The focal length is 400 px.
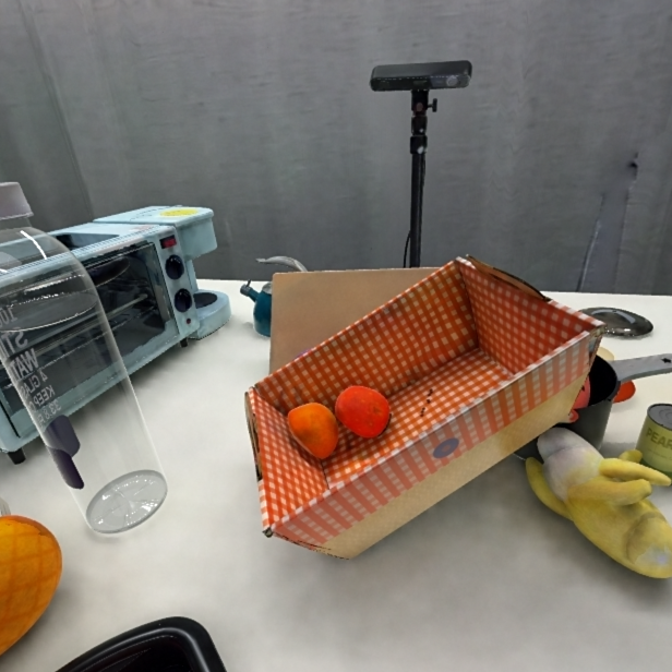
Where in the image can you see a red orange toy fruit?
(362,405)

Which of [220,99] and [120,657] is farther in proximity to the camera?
[220,99]

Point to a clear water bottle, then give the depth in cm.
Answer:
(59, 306), 27.4 cm

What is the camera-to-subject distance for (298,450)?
15.15 inches

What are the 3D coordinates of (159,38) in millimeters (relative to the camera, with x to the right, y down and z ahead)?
(-517, -873, 1163)

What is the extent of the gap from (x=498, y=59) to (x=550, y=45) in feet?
0.406

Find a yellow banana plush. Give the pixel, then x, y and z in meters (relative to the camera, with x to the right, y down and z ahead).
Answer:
(573, 492), at (0.189, 0.124, 0.315)

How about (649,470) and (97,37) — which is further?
(97,37)

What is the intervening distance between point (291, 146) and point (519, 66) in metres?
0.663

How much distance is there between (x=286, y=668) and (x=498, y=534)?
7.53 inches

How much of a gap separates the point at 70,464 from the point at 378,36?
4.023 ft

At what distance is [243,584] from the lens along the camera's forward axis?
1.032ft

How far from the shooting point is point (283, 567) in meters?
0.324

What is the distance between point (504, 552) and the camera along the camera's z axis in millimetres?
321

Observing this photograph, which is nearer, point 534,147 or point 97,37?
point 534,147

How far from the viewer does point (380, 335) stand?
416 millimetres

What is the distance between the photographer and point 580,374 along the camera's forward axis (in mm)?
287

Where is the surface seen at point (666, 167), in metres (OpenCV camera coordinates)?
(0.916, -0.468, 1.084)

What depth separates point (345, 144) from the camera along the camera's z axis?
1.205 meters

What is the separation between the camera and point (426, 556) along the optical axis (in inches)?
12.71
